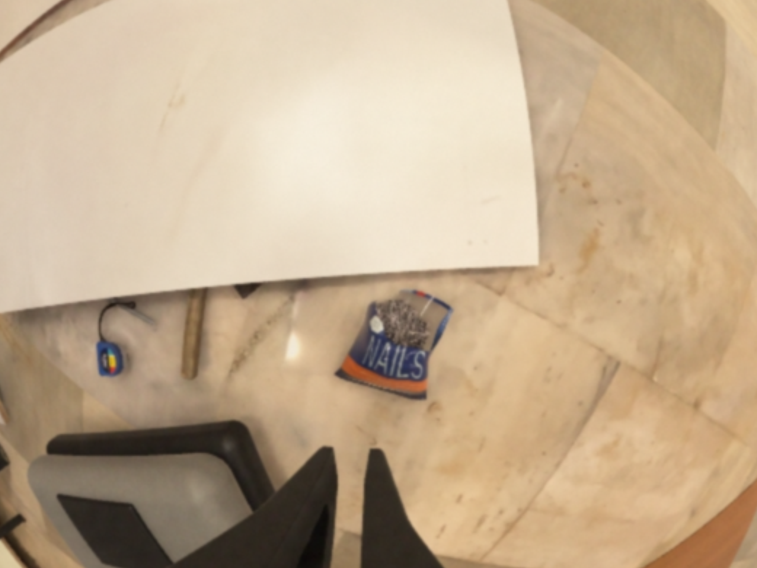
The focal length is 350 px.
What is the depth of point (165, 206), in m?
0.366
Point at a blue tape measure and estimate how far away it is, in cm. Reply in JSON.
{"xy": [111, 359], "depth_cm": 44.1}
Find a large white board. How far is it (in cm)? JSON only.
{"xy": [277, 98], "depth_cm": 36.5}
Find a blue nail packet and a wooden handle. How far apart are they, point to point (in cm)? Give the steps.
Blue nail packet: pixel (393, 360), depth ~ 43.1 cm
Wooden handle: pixel (192, 356), depth ~ 45.6 cm
Offset in the image plane ~ 29.8 cm
Depth offset = 45.6 - 43.1 = 2.5 cm
Distance = sqrt(offset in the image plane**2 + depth offset**2) = sqrt(29.8**2 + 2.5**2) = 29.9 cm
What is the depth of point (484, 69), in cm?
39.5
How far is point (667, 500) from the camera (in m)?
0.597
